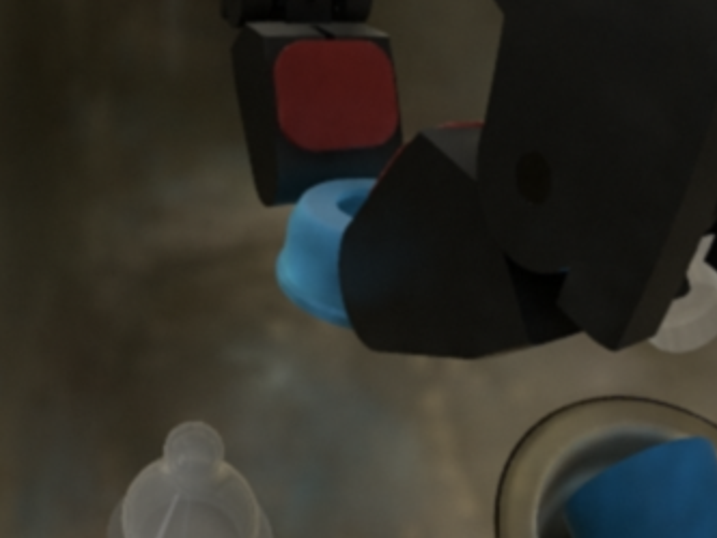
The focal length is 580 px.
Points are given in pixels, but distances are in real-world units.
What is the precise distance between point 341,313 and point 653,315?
8.3cm

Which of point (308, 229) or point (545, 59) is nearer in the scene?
point (545, 59)

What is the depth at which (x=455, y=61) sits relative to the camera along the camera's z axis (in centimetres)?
25.7

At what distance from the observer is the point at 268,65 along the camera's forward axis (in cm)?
14.2

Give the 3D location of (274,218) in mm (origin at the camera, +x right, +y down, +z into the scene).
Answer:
(-35, -21, 241)

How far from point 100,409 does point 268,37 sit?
11.2 cm

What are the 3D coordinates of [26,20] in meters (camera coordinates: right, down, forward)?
(-0.092, -0.071, 0.134)

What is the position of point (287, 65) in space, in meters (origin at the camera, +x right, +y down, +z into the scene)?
(-0.017, -0.052, 0.142)

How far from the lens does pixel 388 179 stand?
3.75 inches

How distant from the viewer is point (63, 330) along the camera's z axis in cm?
15.9

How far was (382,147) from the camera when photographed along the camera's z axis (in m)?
0.158

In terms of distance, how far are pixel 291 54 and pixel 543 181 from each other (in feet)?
0.328

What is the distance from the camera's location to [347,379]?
181 millimetres

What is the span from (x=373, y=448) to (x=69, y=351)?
0.094 metres

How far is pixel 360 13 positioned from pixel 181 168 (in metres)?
0.097

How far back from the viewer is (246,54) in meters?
0.156

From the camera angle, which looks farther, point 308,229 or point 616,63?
point 308,229

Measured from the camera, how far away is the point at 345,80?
5.87 inches

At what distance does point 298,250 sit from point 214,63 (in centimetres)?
10.9

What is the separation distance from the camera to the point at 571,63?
0.053 metres
